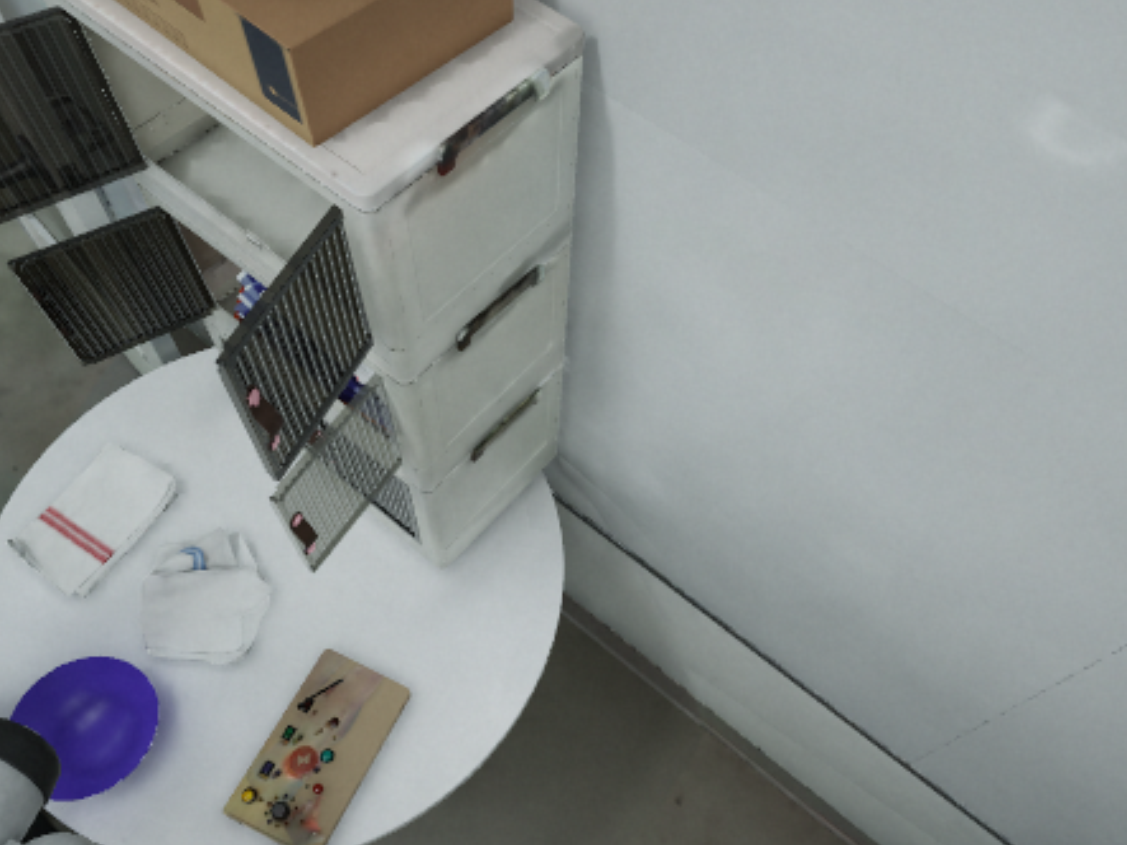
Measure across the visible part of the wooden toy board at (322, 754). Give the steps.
Physical size ≈ 15.0 cm
Edges: (275, 728), (363, 778)
Size in pixels = √((363 - 275)² + (778 - 728)²) = 101 px
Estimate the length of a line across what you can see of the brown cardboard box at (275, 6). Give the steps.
Physical size ≈ 35.6 cm
Edges: (122, 6), (513, 6)
Size in pixels = 513 - 122 = 391 px
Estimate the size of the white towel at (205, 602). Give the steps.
Physical size ≈ 19.7 cm
Edges: (198, 658), (215, 529)
Size in pixels = √((215 - 198)² + (658 - 529)²) = 130 px
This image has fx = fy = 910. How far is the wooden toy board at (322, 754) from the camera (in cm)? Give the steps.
Depth = focal length × physical size / size in pixels = 910 × 15.0 / 101 = 135.1 cm
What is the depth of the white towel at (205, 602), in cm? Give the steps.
Depth = focal length × physical size / size in pixels = 910 × 19.7 / 130 = 137.9 cm
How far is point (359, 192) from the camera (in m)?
0.76
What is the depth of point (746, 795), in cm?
206.9
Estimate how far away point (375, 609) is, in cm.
143.5
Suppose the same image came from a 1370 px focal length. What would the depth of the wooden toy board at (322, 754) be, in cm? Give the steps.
Depth = focal length × physical size / size in pixels = 1370 × 15.0 / 101 = 203.5 cm
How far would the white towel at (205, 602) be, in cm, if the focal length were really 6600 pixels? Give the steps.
Depth = focal length × physical size / size in pixels = 6600 × 19.7 / 130 = 1000.2 cm
